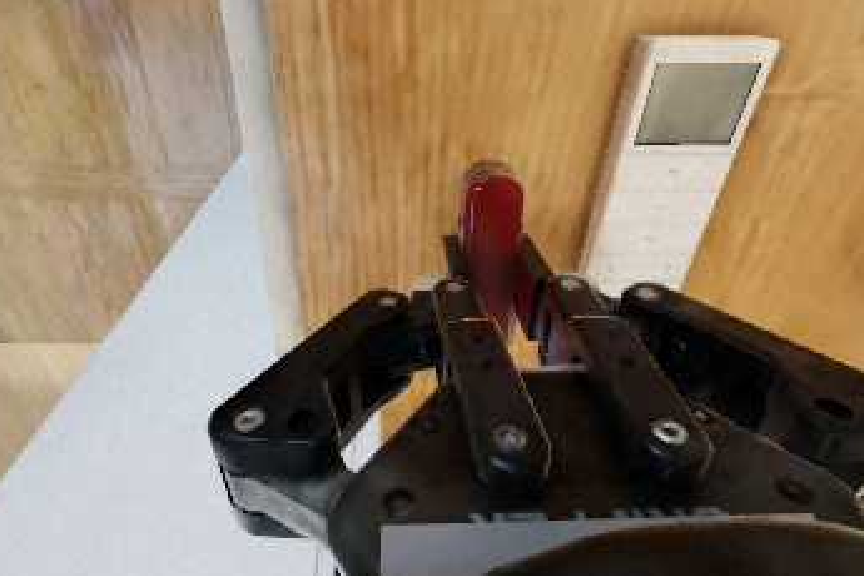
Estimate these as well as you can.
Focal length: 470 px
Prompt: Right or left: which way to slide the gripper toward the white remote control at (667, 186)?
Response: right

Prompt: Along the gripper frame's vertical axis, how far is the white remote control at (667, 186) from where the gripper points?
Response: up 0.022 metres

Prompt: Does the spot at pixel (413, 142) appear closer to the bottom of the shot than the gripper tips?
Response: no

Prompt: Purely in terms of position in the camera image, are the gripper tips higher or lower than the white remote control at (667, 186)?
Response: lower

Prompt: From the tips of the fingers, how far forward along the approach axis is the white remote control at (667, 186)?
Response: 0.014 metres

